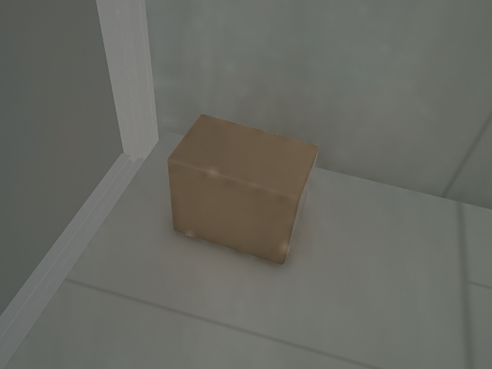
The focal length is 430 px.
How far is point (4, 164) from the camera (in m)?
0.357
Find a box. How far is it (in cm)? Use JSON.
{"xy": [257, 206], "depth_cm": 36.7}
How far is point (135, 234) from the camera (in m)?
0.427
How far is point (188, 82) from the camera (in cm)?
50.6
